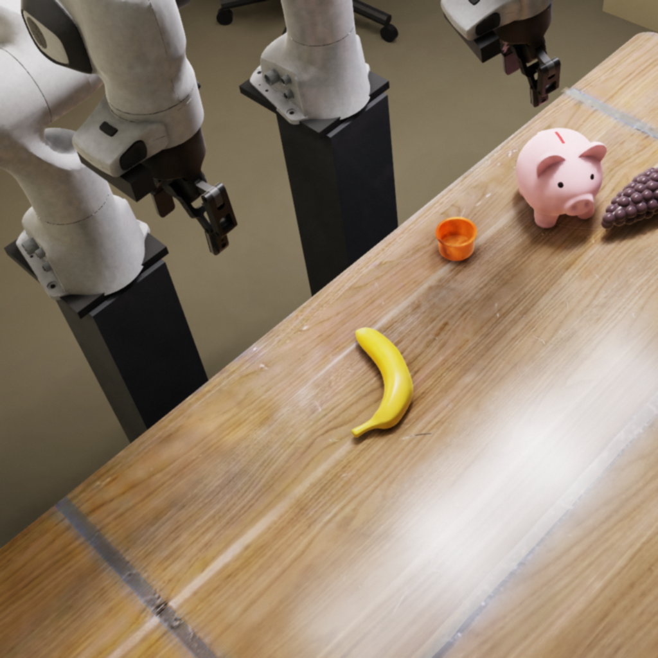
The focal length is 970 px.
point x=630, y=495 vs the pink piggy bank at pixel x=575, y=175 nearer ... point x=630, y=495
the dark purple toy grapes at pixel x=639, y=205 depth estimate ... 1.38 m
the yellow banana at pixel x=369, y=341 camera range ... 1.31 m
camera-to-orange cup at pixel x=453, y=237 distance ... 1.44 m
